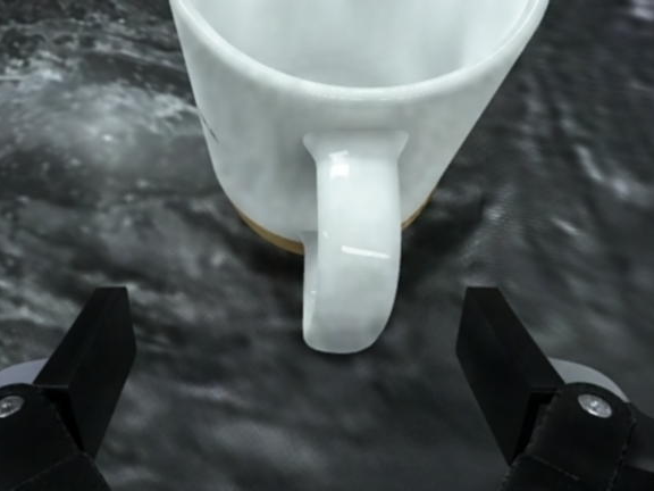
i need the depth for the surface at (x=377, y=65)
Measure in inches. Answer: ~8.1 in.
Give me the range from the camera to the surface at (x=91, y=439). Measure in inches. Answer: ~4.0 in.
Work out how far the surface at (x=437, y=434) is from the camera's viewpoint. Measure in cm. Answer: ~18.9 cm.
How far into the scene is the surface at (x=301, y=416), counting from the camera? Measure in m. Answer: ~0.187 m.
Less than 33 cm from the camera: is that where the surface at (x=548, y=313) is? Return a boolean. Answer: True
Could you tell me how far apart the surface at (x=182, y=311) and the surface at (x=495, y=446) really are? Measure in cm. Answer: ~12.6 cm.
